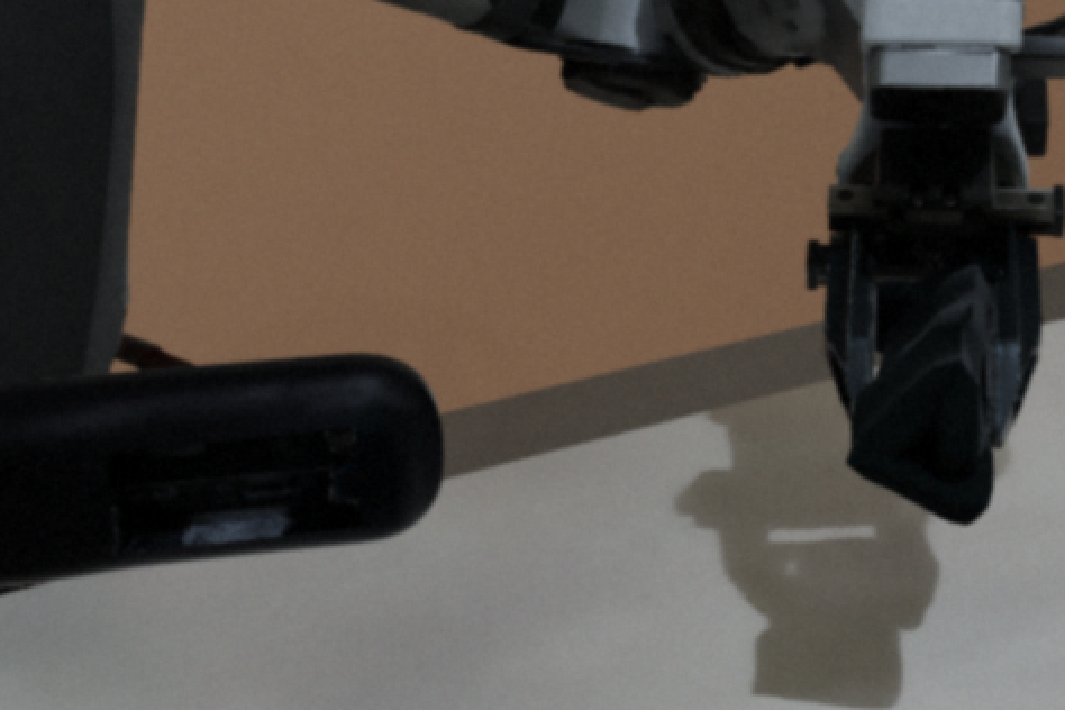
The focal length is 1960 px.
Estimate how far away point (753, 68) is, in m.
0.79
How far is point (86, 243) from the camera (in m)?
0.72
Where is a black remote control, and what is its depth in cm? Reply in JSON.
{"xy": [144, 470], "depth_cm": 39.9}
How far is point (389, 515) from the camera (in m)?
0.41
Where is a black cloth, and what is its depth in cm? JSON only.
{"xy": [922, 369], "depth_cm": 53.6}
